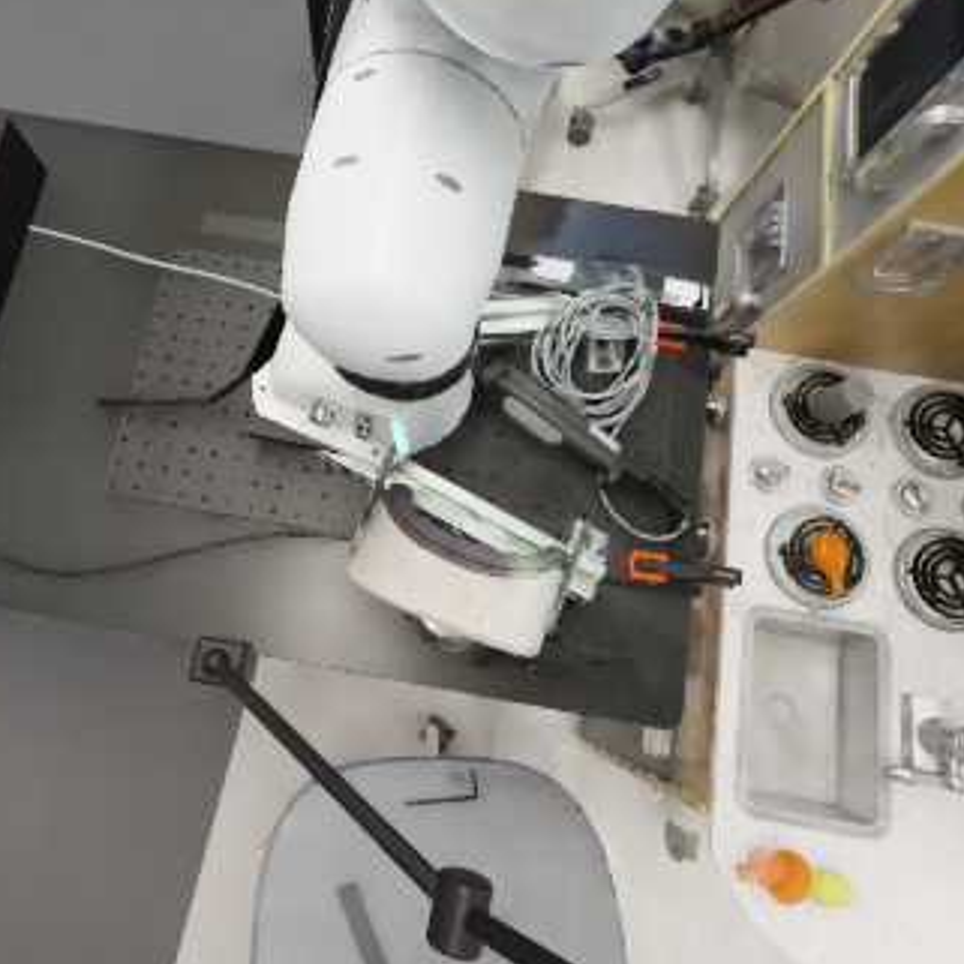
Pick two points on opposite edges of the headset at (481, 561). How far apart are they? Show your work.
Physical size ~ 18.8 cm
Opposite edges: (360, 514), (564, 594)
Size in the image = sqrt((564 - 360)**2 + (594 - 514)**2) = 219 px
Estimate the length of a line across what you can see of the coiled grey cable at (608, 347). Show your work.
Physical size ~ 12.1 cm
Opposite edges: (557, 309), (648, 378)
Size in the image = sqrt((648 - 557)**2 + (378 - 309)**2) = 114 px
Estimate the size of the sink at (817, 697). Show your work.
Physical size ~ 25.1 cm
Opposite edges: (811, 828), (822, 615)
Size in the image = sqrt((822 - 811)**2 + (828 - 615)**2) = 213 px
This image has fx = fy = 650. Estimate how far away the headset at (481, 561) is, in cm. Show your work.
Depth = focal length * physical size / size in the image = 650 * 18.8 / 219 = 55.8 cm
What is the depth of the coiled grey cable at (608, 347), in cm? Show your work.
Depth = focal length * physical size / size in the image = 650 * 12.1 / 114 = 69.0 cm
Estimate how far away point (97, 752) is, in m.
1.291
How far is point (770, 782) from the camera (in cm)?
83.9
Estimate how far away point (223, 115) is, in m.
1.638
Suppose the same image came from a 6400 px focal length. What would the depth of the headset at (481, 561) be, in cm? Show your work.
Depth = focal length * physical size / size in the image = 6400 * 18.8 / 219 = 549.4 cm
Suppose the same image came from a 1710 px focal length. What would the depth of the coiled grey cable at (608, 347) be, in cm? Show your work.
Depth = focal length * physical size / size in the image = 1710 * 12.1 / 114 = 181.5 cm
